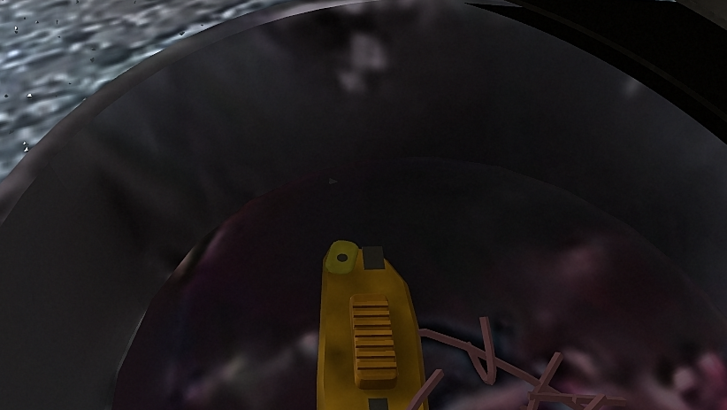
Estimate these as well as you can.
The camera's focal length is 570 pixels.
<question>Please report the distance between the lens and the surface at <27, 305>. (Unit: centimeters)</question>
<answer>13.1 centimeters</answer>
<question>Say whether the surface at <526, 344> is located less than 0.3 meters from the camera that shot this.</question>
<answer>yes</answer>
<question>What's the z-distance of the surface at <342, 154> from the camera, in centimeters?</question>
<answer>22.6 centimeters</answer>
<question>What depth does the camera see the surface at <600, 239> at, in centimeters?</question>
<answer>18.5 centimeters</answer>
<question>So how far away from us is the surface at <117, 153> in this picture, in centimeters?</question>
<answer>15.5 centimeters</answer>
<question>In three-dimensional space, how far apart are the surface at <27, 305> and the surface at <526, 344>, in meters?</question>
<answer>0.127 meters</answer>
